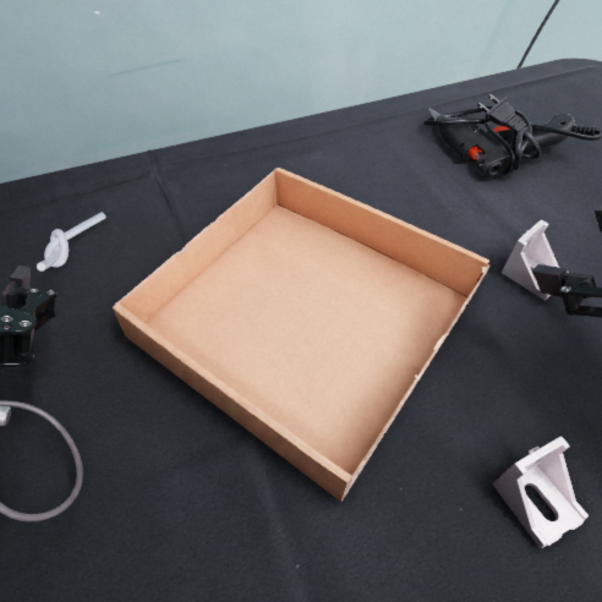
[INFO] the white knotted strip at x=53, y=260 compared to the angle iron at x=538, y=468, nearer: the angle iron
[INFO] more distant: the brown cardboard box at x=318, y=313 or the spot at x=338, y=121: the spot at x=338, y=121
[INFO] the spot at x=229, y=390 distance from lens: 11.6in
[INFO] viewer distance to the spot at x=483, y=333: 14.9in
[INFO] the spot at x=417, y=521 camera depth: 11.6in
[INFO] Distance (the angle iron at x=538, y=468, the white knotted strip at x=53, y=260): 15.3in
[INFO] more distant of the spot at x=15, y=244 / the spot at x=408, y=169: the spot at x=408, y=169
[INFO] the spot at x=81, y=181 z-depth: 18.6in
